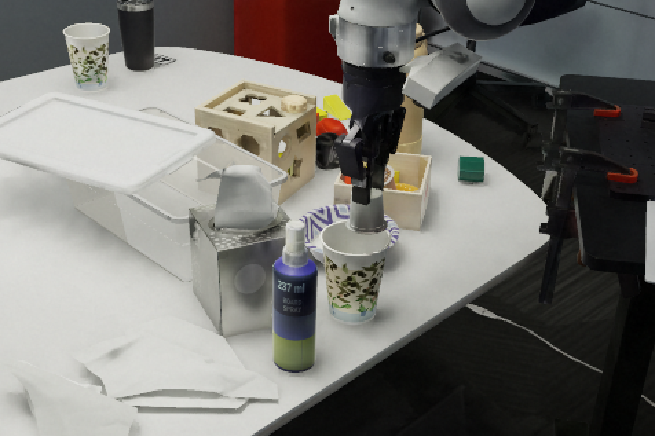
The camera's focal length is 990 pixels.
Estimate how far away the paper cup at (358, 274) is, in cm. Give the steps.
Real size ~ 7.2 cm
Edges: (325, 268), (380, 279)
Size in pixels = sqrt((380 - 325)**2 + (279 - 268)**2) = 56 px
Distance = focal length * real size / size in pixels = 990 * 7.2 / 56 = 127.3 cm
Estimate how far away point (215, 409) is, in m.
1.12
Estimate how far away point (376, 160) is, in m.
1.20
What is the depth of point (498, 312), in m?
2.51
